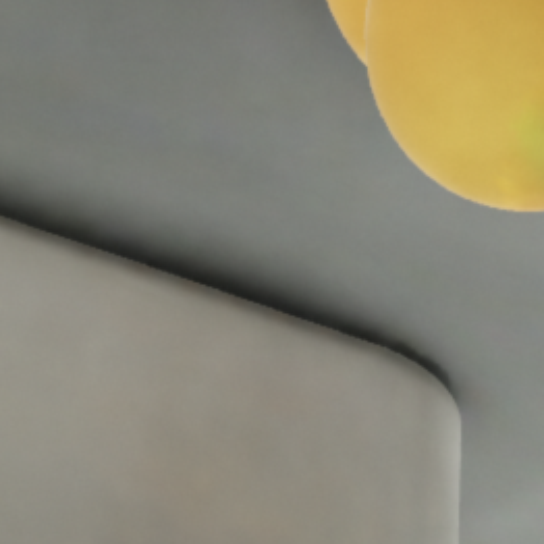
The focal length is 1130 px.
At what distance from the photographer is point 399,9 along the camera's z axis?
118 millimetres

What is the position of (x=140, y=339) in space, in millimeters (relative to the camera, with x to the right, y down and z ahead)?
(-30, 16, 265)

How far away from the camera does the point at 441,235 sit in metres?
0.246

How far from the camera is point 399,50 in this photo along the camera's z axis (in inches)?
4.67

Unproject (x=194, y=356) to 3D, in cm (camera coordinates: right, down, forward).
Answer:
(-1.8, 2.0, 26.7)

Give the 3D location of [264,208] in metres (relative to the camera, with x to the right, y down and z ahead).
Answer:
(-0.001, -0.014, 0.252)

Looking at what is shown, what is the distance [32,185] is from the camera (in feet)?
0.868

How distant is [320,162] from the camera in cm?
23.4

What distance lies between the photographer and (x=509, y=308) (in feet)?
0.868

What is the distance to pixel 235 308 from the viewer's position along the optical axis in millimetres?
278

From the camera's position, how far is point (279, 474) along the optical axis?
0.257m

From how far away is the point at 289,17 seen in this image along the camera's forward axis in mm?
201
